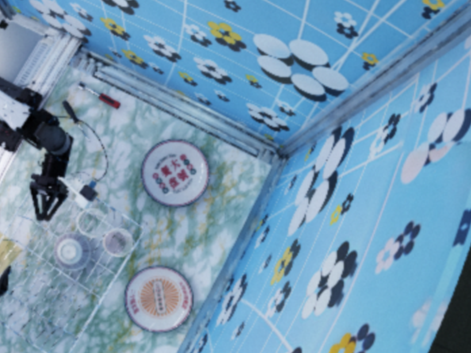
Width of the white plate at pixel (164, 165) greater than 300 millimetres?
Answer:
No
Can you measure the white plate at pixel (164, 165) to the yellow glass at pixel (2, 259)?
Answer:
Approx. 535 millimetres
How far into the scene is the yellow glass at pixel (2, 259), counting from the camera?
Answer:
Approx. 945 millimetres
